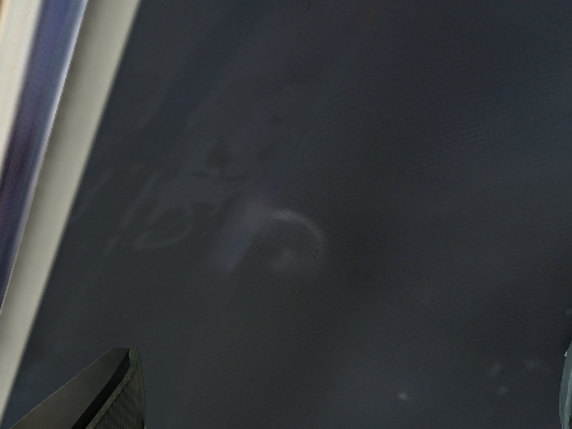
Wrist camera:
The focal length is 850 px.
The actual distance between the point at (319,248) and the point at (171,92) is close to 5 centimeters.
The point at (84,112) is at a depth of 17 centimeters.
In this image, the depth of the point at (211,42) is roughly 16 centimeters.
